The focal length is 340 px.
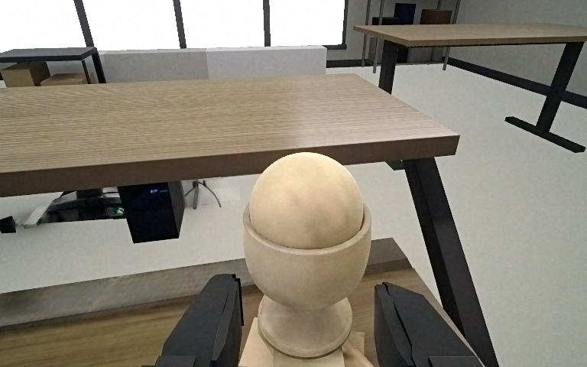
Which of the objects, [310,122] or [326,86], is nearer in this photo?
[310,122]

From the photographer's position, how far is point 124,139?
0.221 meters

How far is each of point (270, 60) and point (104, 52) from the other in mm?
775

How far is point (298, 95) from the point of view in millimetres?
313

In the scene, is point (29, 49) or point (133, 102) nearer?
point (133, 102)

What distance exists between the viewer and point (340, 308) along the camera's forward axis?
150mm

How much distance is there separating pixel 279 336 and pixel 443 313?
17.8 centimetres

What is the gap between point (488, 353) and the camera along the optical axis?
0.245 metres

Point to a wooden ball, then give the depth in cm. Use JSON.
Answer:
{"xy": [325, 195], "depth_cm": 10.8}

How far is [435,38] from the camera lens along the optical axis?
167.9 cm

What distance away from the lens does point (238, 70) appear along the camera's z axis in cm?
169.4

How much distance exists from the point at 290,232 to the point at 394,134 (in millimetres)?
148

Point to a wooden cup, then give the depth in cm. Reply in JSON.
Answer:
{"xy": [312, 300], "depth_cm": 11.6}

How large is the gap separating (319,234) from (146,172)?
0.431ft

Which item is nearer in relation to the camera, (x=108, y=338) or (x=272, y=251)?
(x=272, y=251)

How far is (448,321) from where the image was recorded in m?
0.259

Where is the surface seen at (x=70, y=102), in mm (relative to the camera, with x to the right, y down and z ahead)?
(-191, -70, 293)

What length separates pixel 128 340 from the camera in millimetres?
243

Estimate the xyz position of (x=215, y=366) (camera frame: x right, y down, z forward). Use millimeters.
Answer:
(-20, 48, 89)
